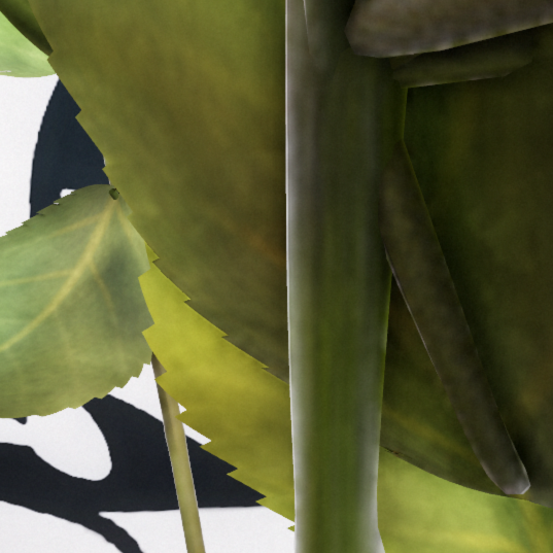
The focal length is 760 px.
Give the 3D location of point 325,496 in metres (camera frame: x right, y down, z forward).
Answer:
(0.003, 0.012, 0.042)

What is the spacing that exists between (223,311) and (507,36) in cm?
2.8

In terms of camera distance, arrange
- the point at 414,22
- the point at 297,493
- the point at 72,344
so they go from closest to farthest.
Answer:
the point at 414,22 < the point at 297,493 < the point at 72,344

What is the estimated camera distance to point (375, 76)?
2.8cm

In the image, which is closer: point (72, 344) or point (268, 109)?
point (268, 109)

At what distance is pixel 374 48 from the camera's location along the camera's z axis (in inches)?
1.01

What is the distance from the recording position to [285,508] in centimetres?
7.0

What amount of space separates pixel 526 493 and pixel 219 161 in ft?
0.085

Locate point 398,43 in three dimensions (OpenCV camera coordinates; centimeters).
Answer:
(0.4, -0.7, 2.4)

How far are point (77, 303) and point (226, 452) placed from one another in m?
0.089

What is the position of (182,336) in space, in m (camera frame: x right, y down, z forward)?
(-0.008, 0.005, 0.064)

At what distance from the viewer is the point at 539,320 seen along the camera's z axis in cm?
3.3

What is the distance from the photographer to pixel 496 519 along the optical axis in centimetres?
7.0

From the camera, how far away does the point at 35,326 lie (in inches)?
5.73

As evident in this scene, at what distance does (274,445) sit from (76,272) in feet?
0.317

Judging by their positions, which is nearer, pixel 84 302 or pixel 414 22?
pixel 414 22

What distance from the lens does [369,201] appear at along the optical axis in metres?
0.031

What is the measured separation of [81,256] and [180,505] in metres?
0.058

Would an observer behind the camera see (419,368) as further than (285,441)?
No

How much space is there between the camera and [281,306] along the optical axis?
0.151ft

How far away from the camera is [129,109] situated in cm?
4.6

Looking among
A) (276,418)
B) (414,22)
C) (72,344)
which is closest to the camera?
(414,22)
